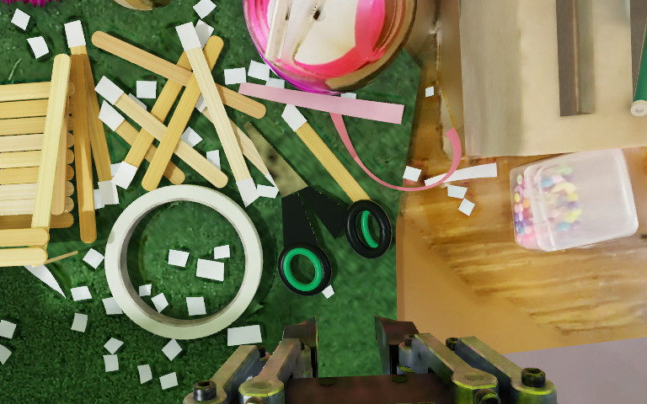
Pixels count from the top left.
Euclidean the clear bead box near x=577, y=193–the spot at pixel x=77, y=183 (centimeters): 30.7
the pink strip near x=329, y=103 depth from viewpoint (centimeters): 30.9
range to the wooden stick bench near x=31, y=230 (centimeters): 27.5
depth of the clear bead box near x=577, y=193 (centimeters): 29.7
the taped stick near x=198, y=69 distance from viewpoint (centimeters): 30.3
spatial distance the wooden stick bench near x=31, y=230 to the taped stick near x=198, y=69 (centimeters): 13.2
measured depth of the white tape roll near x=112, y=257 (centimeters): 30.6
the spot at pixel x=176, y=7 z distance from camera (centimeters): 30.9
